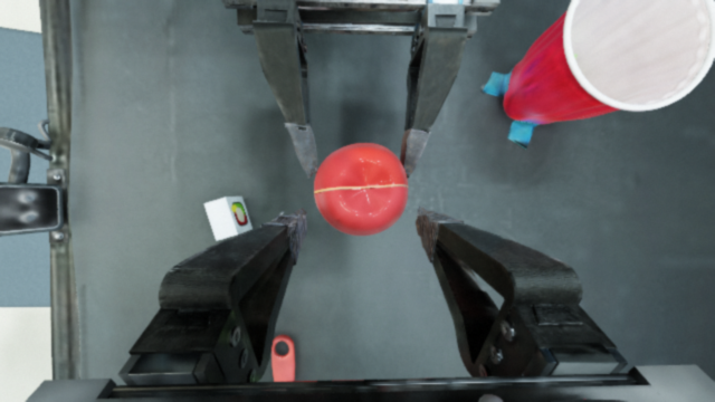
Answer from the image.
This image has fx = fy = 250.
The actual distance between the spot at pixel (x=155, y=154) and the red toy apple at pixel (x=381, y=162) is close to 26.7 cm.
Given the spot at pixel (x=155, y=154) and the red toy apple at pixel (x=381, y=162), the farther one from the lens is the spot at pixel (x=155, y=154).
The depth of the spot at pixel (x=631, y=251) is 28.4 cm.
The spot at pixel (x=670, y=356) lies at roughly 28.9 cm from the camera.
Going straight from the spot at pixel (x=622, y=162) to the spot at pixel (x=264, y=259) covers 38.2 cm.
